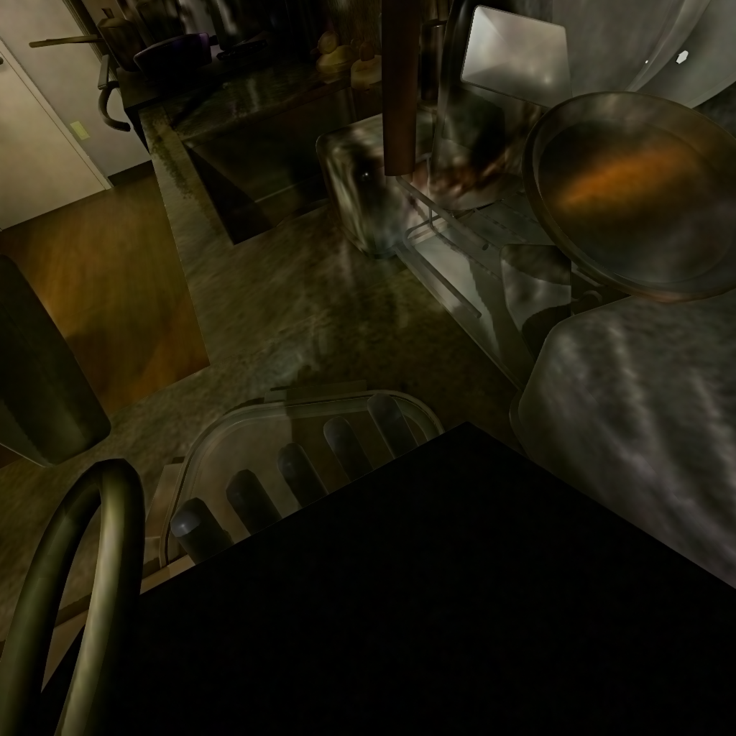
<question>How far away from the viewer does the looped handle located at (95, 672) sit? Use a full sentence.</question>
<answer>From the lens, the looped handle located at (95, 672) is about 55mm away.</answer>
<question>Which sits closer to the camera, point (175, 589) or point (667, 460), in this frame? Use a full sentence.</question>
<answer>In the comparison between point (175, 589) and point (667, 460), the closer to the camera is point (175, 589).</answer>
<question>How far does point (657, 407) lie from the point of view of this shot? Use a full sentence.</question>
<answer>The distance from the camera to point (657, 407) is 153mm.</answer>
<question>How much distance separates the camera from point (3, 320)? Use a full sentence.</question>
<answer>Along the camera's viewing axis, point (3, 320) is 68mm out.</answer>
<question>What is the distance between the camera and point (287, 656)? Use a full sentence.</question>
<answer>The camera is separated from point (287, 656) by 65mm.</answer>
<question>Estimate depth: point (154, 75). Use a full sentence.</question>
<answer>Point (154, 75) lies at roughly 1029mm from the camera.</answer>
